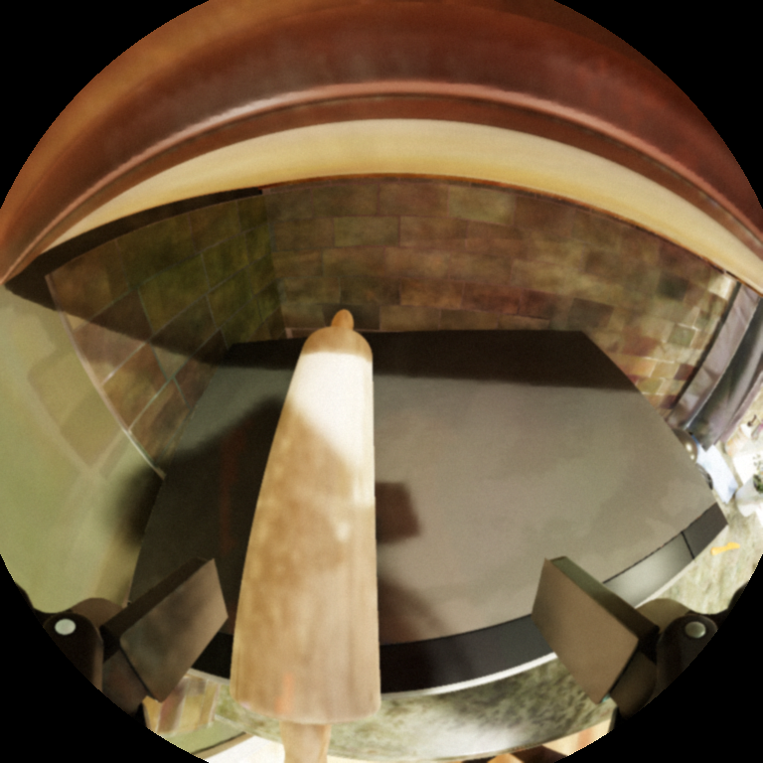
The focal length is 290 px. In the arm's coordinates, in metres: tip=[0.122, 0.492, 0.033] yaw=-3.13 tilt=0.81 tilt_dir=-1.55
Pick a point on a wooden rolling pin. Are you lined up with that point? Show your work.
Wooden rolling pin: pixel (297, 525)
Spot straight below the gripper: (382, 611)
Offset right in the picture ≈ -0.035 m
Offset up in the picture ≈ 0.028 m
Picture right, in the arm's axes = (cos(yaw), sin(yaw)) = (cos(-3.13), sin(-3.13)) = (-1.000, -0.012)
Picture up, in the arm's axes = (-sin(yaw), cos(yaw)) = (0.012, -1.000)
Move = offset right * picture right + offset up * picture up = -0.035 * (-1.000, -0.012) + 0.028 * (0.012, -1.000) = (0.035, -0.028) m
Goal = tip + move = (0.122, 0.492) + (0.035, -0.028) = (0.157, 0.464) m
Distance to move = sqrt(0.035^2 + (-0.028)^2) = 0.045 m
Lined up (within 0.02 m)? 0.045 >= 0.02, so no
